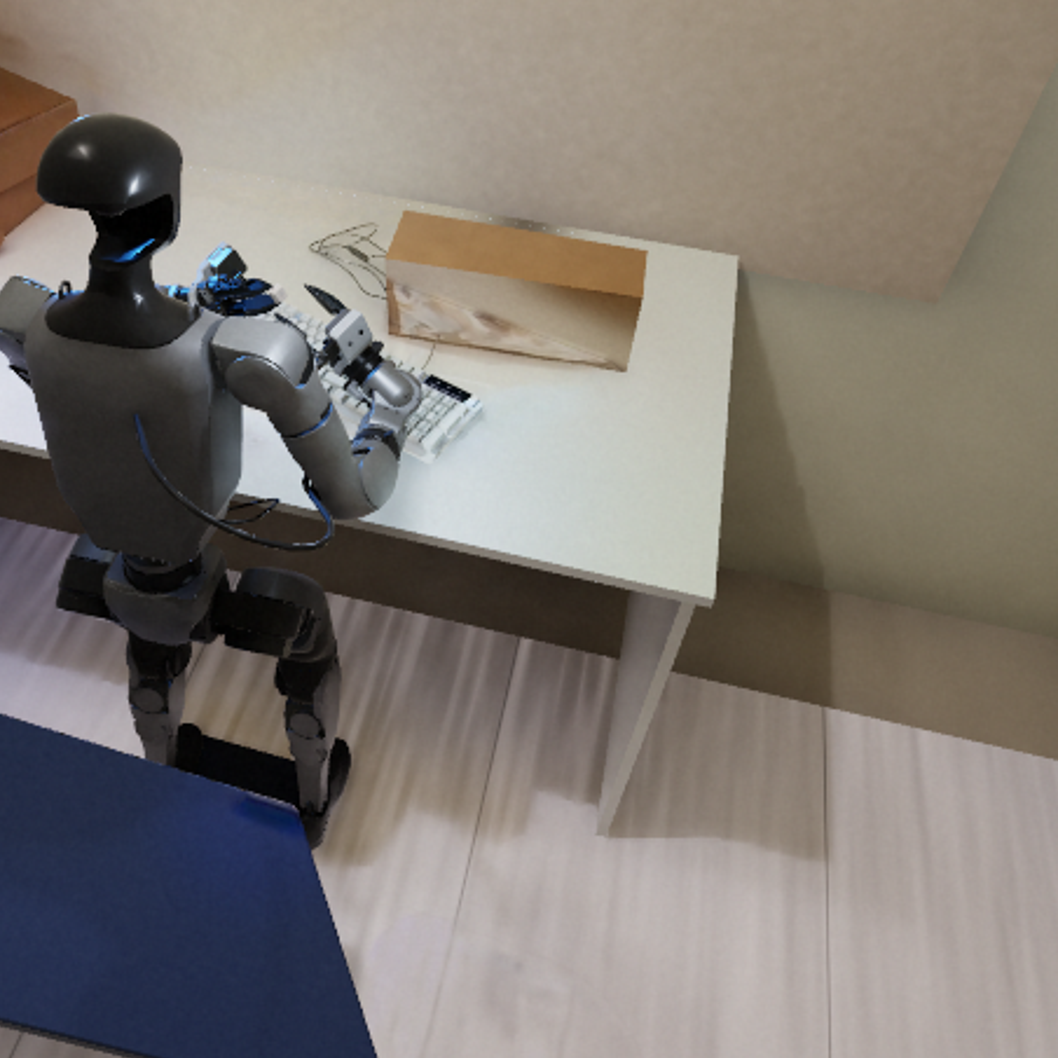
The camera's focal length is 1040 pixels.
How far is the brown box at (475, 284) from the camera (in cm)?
143.6
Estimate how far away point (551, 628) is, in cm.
214.7
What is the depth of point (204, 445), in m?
1.075
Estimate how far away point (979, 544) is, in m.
2.041
